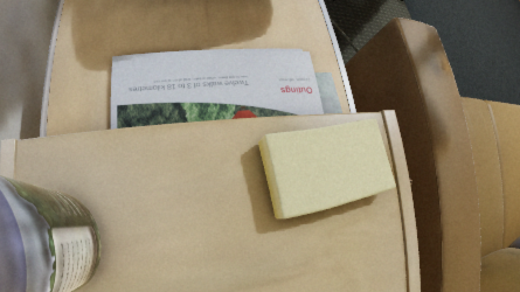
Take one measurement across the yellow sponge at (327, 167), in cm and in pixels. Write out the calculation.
Real size: about 6.5 cm
Opposite edges: (318, 128), (336, 206)
Apparent size = sqrt((336 - 318)^2 + (206 - 128)^2) = 80 px
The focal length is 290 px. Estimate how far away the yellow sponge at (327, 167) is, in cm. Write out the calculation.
Depth = focal length * real size / apparent size = 290 * 6.5 / 80 = 23.6 cm
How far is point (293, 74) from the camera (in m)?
0.299
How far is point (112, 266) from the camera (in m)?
0.206
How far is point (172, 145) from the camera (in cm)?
23.5
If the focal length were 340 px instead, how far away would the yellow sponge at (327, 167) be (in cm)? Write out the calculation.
Depth = focal length * real size / apparent size = 340 * 6.5 / 80 = 27.6 cm
